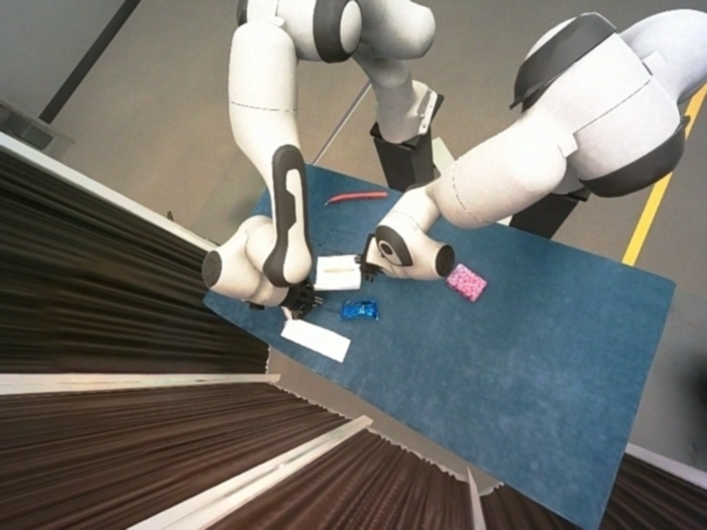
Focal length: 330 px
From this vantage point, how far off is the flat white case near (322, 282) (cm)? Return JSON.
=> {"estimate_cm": 101.7}
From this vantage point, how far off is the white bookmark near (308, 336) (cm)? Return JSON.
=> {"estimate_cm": 97.7}
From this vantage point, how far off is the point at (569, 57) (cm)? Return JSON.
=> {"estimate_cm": 35.7}
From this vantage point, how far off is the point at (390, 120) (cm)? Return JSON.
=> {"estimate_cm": 100.5}
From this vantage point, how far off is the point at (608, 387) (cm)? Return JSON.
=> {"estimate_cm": 75.6}
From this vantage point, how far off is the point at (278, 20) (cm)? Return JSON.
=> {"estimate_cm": 50.6}
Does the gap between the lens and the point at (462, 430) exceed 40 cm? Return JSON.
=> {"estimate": true}
